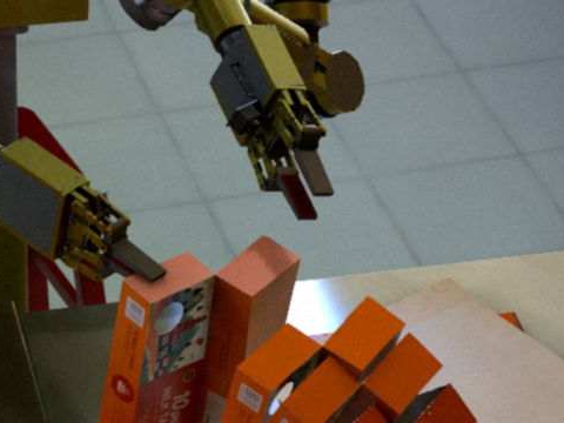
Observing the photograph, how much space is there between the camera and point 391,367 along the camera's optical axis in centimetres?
277.8

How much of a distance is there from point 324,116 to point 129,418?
1.731 feet

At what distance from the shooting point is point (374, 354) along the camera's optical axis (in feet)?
9.073

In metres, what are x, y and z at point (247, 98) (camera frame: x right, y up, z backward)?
(-0.037, 0.120, -2.839)

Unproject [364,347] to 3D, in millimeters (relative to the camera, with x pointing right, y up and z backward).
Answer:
(85, -140, -2769)

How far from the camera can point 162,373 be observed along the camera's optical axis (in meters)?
2.818

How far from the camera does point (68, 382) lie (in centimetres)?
319.6

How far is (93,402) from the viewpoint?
10.390ft

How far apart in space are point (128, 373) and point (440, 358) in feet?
1.807

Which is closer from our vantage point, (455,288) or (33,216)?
(33,216)

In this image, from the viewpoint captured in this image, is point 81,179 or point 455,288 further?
point 455,288

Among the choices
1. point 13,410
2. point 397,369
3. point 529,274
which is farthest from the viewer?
point 529,274

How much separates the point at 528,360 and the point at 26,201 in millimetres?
730

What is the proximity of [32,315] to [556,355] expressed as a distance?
0.643 meters

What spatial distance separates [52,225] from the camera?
110.24 inches

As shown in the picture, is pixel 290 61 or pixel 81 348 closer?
pixel 290 61

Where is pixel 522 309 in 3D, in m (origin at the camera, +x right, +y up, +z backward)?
(0.300, -0.123, -3.355)

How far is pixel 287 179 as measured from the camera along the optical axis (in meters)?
2.804

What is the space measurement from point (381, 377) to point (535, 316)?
0.617 metres

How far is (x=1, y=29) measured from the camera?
3.293m

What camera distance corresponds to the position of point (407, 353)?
9.169 ft

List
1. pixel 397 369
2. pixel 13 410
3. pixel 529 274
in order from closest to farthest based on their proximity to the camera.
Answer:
1. pixel 397 369
2. pixel 13 410
3. pixel 529 274

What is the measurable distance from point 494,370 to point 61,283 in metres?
1.217
